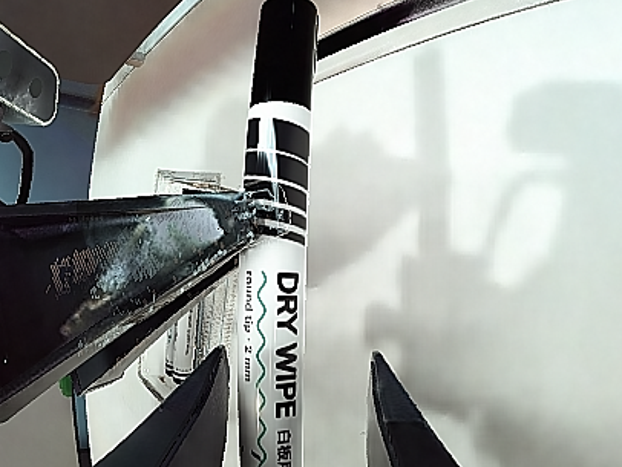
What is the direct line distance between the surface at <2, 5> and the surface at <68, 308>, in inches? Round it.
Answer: 17
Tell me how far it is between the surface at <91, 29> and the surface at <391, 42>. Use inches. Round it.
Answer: 15
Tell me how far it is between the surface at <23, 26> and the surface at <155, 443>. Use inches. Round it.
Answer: 20
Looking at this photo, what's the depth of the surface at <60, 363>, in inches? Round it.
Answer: 3
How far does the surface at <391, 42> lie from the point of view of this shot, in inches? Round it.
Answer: 8
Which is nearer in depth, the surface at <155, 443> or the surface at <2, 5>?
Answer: surface at <155, 443>
